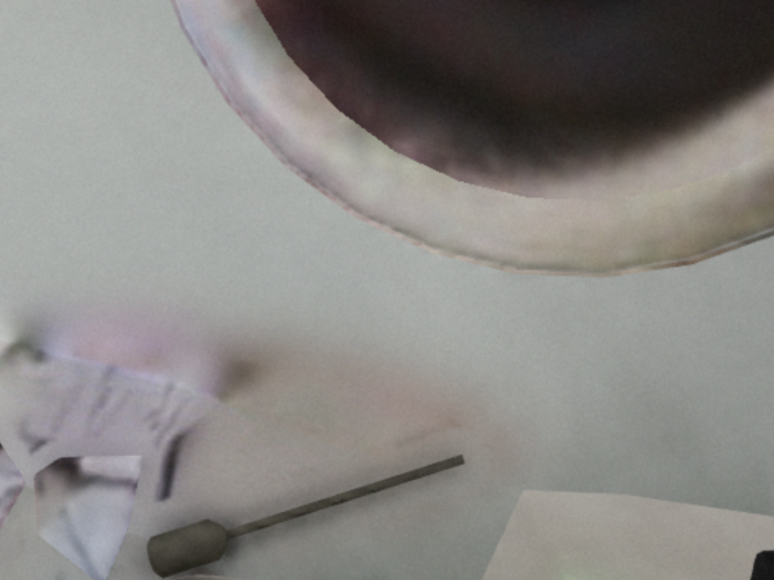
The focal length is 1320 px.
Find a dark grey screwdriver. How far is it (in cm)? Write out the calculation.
Position in the image: (213, 545)
Edge pixels: (149, 560), (463, 459)
Span in the image = √((463 - 149)² + (560 - 459)²) = 330 px
Physical span ≈ 11.0 cm
Distance = focal length × physical span / span in the image = 1320 × 11.0 / 330 = 44.0 cm
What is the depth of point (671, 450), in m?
0.44
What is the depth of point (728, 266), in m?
0.43
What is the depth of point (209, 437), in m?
0.45
